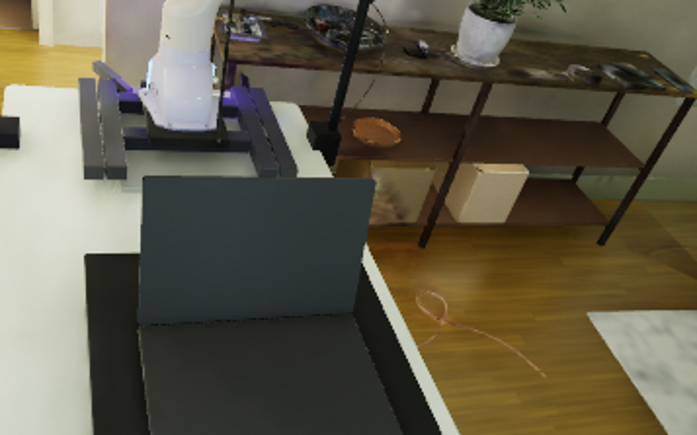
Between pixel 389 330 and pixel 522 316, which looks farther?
pixel 522 316

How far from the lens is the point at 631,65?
2671 mm

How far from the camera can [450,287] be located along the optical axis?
2621 mm

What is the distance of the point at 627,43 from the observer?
2.86 m

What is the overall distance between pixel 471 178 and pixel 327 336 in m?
1.70

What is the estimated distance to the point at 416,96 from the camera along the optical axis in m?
2.71

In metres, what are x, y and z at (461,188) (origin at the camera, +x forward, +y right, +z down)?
(2.722, 0.438, -0.113)

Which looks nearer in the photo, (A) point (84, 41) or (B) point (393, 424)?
(B) point (393, 424)

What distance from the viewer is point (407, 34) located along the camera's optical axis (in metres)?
2.45

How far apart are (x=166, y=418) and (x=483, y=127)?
84.05 inches

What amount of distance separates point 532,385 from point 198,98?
149.4 cm

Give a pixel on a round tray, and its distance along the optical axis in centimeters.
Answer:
(327, 10), 234.8 centimeters

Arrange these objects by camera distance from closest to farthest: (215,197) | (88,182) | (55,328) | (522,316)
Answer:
1. (215,197)
2. (55,328)
3. (88,182)
4. (522,316)

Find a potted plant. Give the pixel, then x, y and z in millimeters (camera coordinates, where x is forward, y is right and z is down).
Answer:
(483, 30), at (2282, 432, -603)

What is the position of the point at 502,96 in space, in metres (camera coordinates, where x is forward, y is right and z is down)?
(2.840, 0.618, -0.485)

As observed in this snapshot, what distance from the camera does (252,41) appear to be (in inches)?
83.16

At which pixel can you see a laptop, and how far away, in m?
(317, 408), 0.958 m

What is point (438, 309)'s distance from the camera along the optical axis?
8.231 ft

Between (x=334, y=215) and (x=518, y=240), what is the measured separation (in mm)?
2078

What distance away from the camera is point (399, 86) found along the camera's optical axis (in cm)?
265.8
